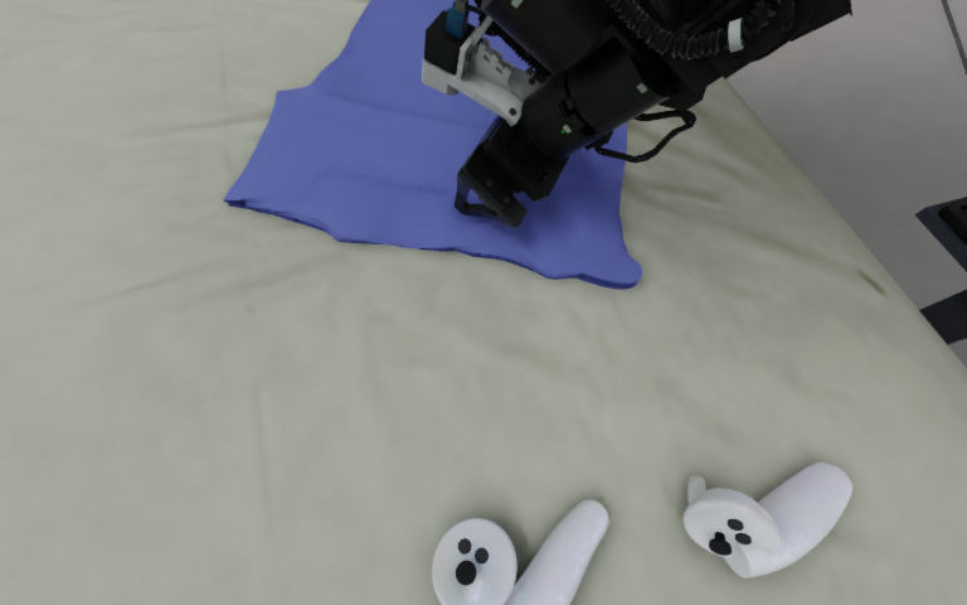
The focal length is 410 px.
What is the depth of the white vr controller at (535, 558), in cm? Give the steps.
Physical size ≈ 10.7 cm
Edge pixels: (432, 576), (595, 549)
Size in the image = √((595 − 432)² + (576 − 549)²) = 165 px
Distance from the camera = focal length × physical size ÷ size in the image = 410 × 10.7 ÷ 165 = 26.6 cm
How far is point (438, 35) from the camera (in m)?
0.295
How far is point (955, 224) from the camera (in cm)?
39.9
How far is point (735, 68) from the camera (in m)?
0.210
